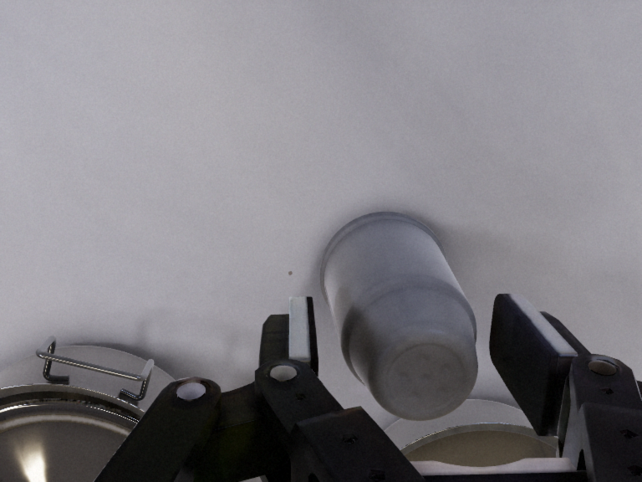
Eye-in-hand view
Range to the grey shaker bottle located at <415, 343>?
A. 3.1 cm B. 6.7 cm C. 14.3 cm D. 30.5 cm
C
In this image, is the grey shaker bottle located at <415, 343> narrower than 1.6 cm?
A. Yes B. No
B
